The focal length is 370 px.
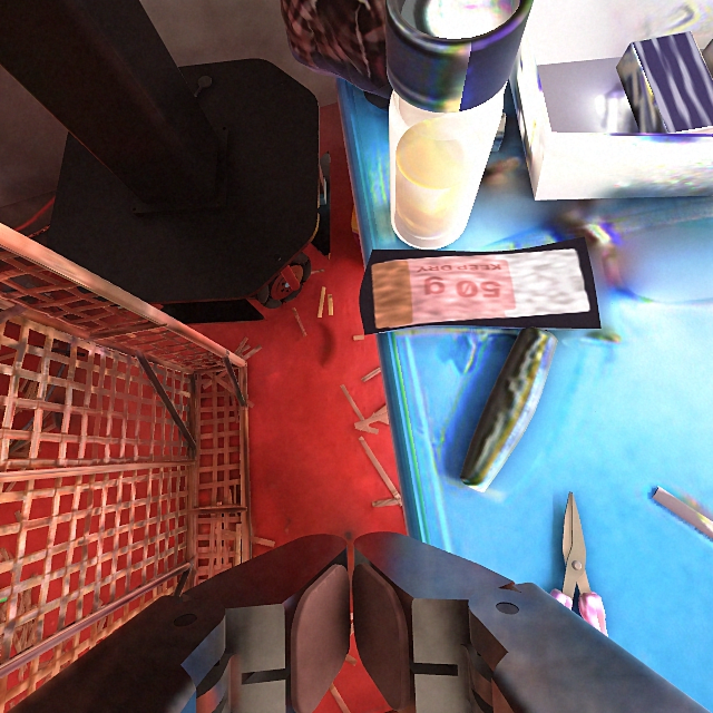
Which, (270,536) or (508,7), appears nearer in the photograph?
(508,7)

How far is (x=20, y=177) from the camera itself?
99.6 cm

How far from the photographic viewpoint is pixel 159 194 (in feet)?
2.164

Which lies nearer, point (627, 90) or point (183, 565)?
point (627, 90)

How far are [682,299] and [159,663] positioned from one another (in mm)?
444

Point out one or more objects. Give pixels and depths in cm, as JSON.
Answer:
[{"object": "jar", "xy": [430, 189], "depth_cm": 28.6}, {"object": "printed packet", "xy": [435, 292], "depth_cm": 32.5}, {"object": "thin strip", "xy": [700, 519], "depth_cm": 29.5}]

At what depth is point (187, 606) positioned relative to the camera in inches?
3.58

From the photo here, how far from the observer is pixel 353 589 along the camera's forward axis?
0.121m

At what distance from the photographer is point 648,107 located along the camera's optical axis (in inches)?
14.25

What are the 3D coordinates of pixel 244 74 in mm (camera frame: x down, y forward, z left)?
(-568, 749, 225)

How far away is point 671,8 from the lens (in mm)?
364

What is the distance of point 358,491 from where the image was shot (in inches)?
31.15

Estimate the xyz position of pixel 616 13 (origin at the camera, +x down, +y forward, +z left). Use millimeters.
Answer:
(-339, 368, -257)

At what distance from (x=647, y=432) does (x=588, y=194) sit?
0.229 m

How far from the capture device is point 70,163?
741mm

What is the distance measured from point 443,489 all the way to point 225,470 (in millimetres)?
633

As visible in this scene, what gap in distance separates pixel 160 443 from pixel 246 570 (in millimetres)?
731

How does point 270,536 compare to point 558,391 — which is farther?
point 270,536
